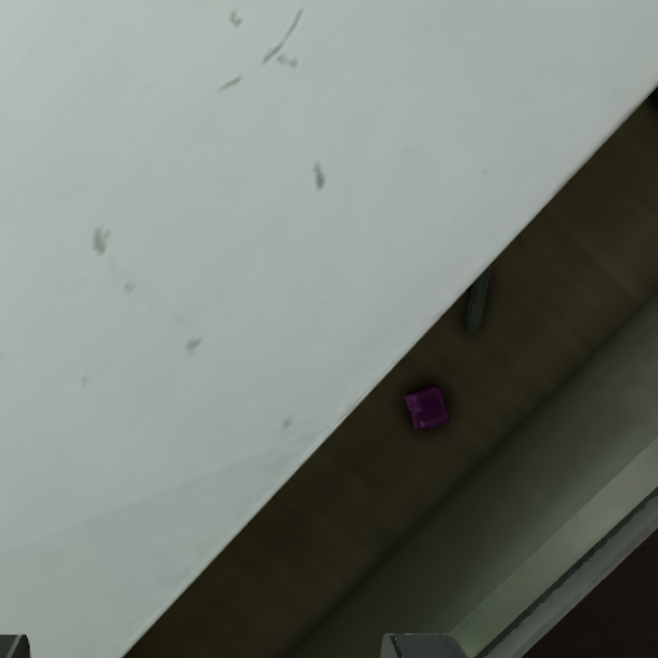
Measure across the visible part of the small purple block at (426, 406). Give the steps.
True size ≈ 2.4 cm
Opposite edges: (421, 388), (433, 426)
Size in pixels = √((433 − 421)² + (426 − 388)²) = 40 px
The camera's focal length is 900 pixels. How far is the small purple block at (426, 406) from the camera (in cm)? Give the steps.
Depth = focal length × true size ÷ size in pixels = 900 × 2.4 ÷ 40 = 54.0 cm
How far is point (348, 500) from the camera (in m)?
0.554
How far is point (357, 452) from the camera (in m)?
0.548
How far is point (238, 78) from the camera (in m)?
0.281
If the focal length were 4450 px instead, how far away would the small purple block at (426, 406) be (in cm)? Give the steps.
Depth = focal length × true size ÷ size in pixels = 4450 × 2.4 ÷ 40 = 267.0 cm
